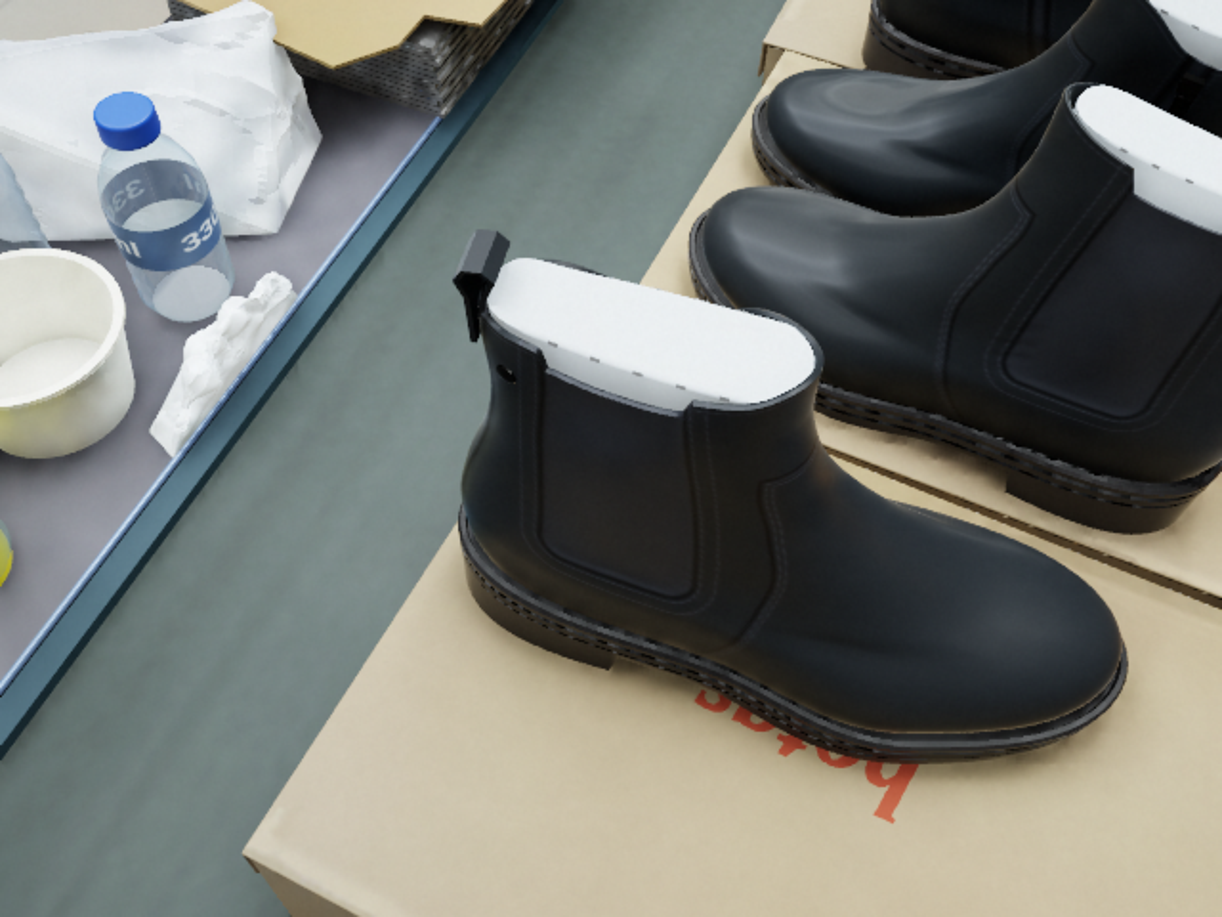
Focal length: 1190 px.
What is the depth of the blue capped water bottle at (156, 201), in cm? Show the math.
True size ≈ 13.6 cm
Edges: (110, 93), (206, 316)
Size in the image = √((206 − 110)² + (316 − 93)²) = 243 px
Depth = focal length × true size / size in the image = 1190 × 13.6 / 243 = 66.6 cm
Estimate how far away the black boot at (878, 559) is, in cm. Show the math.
True size ≈ 24.4 cm
Edges: (483, 418), (1126, 647)
Size in the image = √((1126 − 483)² + (647 − 418)²) = 683 px
Depth = focal length × true size / size in the image = 1190 × 24.4 / 683 = 42.5 cm
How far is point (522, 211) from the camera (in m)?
0.780
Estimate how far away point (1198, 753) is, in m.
0.450
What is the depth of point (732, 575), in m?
0.400
